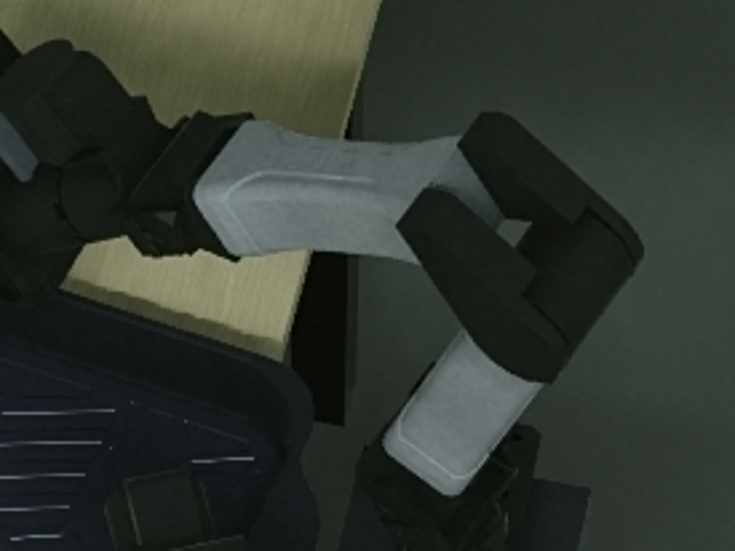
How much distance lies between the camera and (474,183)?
4.145 metres

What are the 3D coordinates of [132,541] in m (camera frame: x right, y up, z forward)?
(-0.131, -0.148, 4.176)

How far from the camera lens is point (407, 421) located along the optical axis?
14.147ft

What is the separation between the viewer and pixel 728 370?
5.414 meters

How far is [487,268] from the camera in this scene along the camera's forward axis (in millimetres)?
4099

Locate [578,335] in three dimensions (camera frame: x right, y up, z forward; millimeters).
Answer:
(116, -33, 4125)

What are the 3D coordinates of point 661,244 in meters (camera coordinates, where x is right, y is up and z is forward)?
(0.215, 0.022, 5.470)

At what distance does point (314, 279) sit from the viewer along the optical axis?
17.135 ft

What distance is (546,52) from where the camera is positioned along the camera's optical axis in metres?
5.557

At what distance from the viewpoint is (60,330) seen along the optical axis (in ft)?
14.697

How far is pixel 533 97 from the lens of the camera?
5.536 metres

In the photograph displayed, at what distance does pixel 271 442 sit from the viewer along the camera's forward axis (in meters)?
4.458
